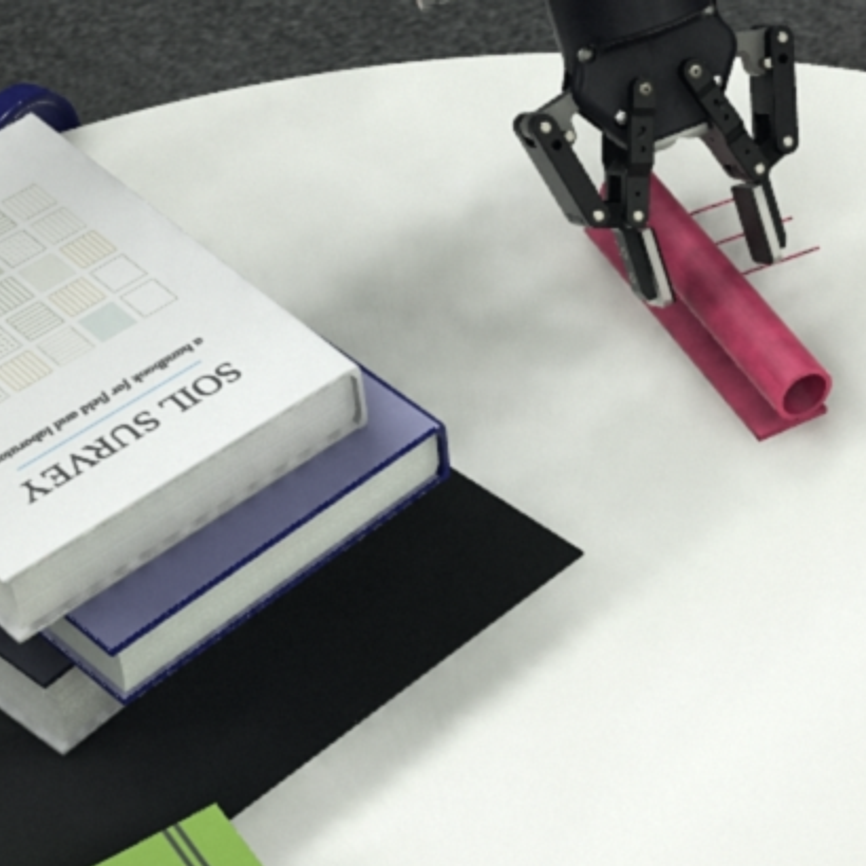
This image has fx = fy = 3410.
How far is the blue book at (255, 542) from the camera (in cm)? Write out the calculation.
Real span ~ 18.2 cm
Edges: (107, 690), (404, 395)
Apparent span = sqrt((404 - 107)**2 + (690 - 395)**2) = 419 px
Distance = focal length * real span / apparent span = 3410 * 18.2 / 419 = 148.1 cm
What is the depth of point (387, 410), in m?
1.459
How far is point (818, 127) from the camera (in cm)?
169.9
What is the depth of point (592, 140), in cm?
170.1
